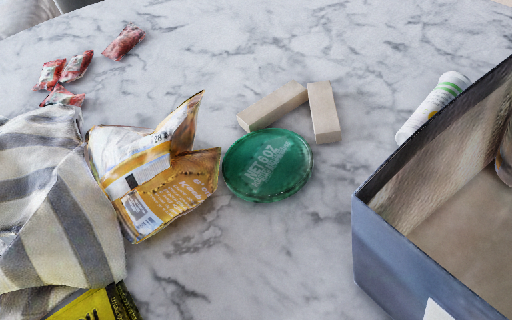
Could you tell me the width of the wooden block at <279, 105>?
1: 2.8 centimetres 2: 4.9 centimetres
1
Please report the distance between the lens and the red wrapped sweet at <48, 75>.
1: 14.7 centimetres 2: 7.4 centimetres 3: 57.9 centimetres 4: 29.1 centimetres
3
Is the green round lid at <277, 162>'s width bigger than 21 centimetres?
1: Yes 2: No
2
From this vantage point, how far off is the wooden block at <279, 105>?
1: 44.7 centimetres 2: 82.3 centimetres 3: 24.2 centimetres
1
